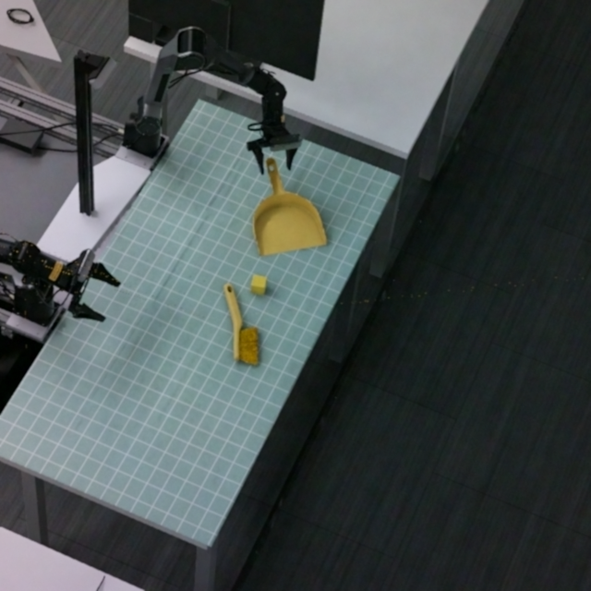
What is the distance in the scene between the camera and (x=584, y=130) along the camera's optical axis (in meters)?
5.975

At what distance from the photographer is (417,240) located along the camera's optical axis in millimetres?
5664

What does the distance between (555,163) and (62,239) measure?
1.938 meters

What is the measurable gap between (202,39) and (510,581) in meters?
1.739

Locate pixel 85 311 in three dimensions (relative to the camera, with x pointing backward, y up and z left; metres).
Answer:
(-4.295, -0.039, 0.501)

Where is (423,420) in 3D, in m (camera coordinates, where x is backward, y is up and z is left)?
(-5.289, -0.368, -0.376)

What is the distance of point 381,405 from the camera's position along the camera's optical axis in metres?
5.307

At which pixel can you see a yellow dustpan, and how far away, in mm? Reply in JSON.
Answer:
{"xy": [292, 227], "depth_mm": 4712}

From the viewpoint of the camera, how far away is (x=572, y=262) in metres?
5.660

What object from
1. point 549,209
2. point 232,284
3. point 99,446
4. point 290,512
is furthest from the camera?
point 549,209

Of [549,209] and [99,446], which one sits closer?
[99,446]

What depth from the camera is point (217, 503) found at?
4.239 meters

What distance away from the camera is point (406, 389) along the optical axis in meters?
5.347

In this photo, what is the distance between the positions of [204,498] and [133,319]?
0.531 meters

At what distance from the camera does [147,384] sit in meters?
4.411

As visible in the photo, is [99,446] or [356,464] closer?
[99,446]

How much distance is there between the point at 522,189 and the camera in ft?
19.068

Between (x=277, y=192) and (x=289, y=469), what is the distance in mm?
886

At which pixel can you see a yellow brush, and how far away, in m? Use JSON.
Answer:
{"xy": [242, 338], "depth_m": 4.495}
